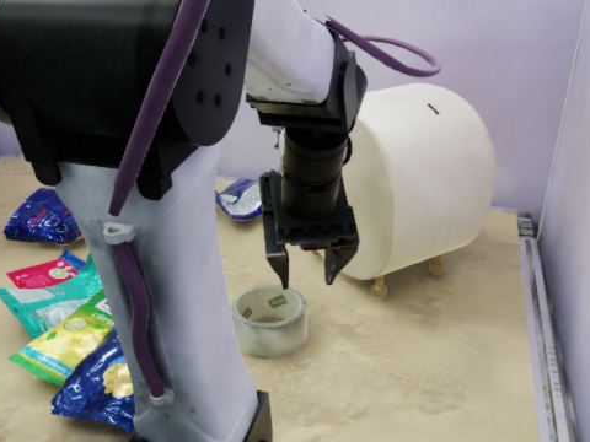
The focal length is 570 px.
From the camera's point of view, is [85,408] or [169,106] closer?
[169,106]

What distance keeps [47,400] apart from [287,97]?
41.7cm

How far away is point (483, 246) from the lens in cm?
89.7

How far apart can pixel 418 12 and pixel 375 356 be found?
58.7cm

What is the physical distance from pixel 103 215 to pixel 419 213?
0.500 metres

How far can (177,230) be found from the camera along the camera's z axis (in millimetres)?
248

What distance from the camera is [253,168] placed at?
1.151 m

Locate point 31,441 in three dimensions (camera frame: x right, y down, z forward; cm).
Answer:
(-25.2, 21.1, 54.8)

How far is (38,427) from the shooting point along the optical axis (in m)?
0.563

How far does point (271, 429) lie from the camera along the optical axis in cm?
38.9

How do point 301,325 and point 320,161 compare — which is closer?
point 320,161

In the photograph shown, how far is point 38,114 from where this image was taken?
225 mm

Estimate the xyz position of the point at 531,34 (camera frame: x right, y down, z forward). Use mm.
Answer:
(377, -296, 902)

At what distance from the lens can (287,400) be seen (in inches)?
23.34

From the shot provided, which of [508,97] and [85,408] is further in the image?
[508,97]

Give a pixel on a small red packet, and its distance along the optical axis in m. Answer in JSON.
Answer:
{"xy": [51, 278], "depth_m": 0.769}

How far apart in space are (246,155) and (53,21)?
941 millimetres

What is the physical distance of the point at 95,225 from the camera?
9.85 inches
